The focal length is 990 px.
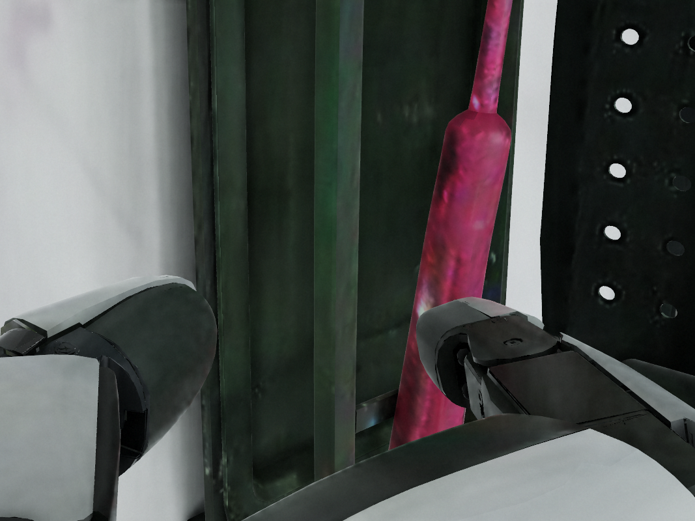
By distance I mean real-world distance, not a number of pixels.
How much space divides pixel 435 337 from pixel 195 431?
0.21m

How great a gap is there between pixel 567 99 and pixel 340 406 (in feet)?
0.61

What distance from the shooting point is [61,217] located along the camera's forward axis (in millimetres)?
321

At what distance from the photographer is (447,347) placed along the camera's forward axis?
0.19m

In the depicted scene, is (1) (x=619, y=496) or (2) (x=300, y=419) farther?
(2) (x=300, y=419)

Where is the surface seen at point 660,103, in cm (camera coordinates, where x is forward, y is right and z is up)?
(39.4, 12.4, 6.2)

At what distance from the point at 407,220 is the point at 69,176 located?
165 millimetres

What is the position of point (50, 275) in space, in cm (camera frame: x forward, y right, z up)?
(32.3, -9.8, -0.5)

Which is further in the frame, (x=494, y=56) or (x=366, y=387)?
(x=366, y=387)

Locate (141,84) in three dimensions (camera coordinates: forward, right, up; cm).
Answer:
(33.1, -6.9, 5.9)

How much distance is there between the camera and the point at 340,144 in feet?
0.93

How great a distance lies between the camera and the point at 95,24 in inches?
12.32

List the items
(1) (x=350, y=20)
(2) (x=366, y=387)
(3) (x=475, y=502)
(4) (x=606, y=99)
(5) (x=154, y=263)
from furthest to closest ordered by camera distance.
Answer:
1. (2) (x=366, y=387)
2. (4) (x=606, y=99)
3. (5) (x=154, y=263)
4. (1) (x=350, y=20)
5. (3) (x=475, y=502)

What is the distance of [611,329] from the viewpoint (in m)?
0.43

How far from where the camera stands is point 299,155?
37.8cm

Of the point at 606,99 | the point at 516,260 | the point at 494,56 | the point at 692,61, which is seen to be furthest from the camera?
the point at 516,260

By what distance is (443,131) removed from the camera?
43.8 cm

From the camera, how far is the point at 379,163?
412 mm

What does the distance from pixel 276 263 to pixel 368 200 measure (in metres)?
0.05

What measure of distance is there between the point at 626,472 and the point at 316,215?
0.19 meters

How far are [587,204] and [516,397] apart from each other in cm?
28.6

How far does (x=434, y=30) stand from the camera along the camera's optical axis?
41.7cm

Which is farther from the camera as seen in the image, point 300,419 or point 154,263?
point 300,419
